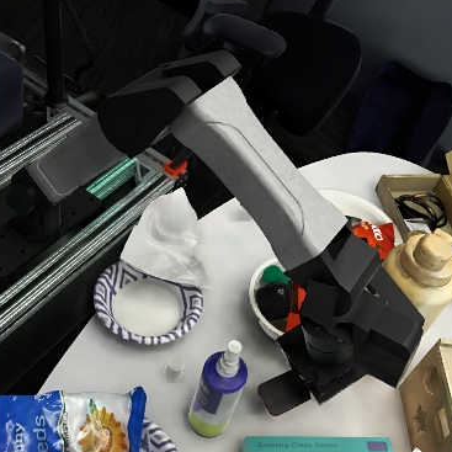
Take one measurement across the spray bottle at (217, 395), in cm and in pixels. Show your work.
True span ≈ 5.0 cm
Endpoints: (197, 389), (237, 402)
Span in the image = sqrt((237 - 197)^2 + (402 - 389)^2) = 42 px
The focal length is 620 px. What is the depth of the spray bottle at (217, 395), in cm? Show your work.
Distance = focal length * true span / span in the image = 620 * 5.0 / 42 = 73.8 cm
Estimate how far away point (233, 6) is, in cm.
171.0
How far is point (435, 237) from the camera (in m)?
0.755
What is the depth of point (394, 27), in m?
2.350
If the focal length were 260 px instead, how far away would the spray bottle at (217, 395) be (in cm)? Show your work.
Distance = focal length * true span / span in the image = 260 * 5.0 / 42 = 31.0 cm
